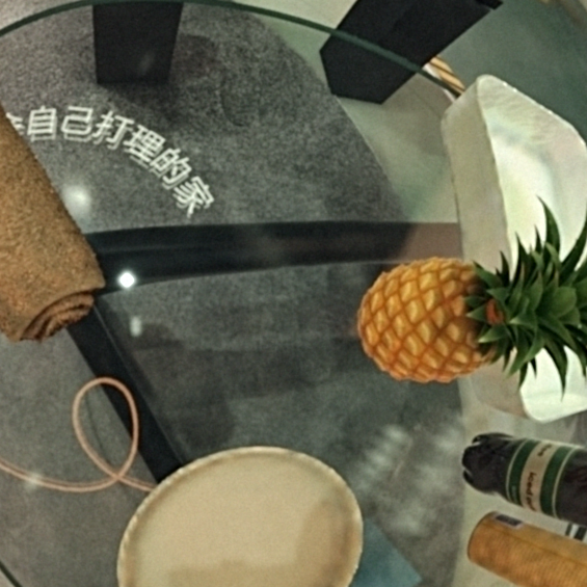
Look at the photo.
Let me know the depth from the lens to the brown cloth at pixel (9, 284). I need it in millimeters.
194 millimeters

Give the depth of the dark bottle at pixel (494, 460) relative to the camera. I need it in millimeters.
318 millimeters

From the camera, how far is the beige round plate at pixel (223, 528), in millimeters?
262 millimeters

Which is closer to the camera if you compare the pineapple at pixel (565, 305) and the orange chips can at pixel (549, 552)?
the pineapple

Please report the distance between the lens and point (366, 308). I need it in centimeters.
30.0 centimeters

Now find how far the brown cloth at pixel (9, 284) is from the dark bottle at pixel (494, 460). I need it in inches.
16.0 inches

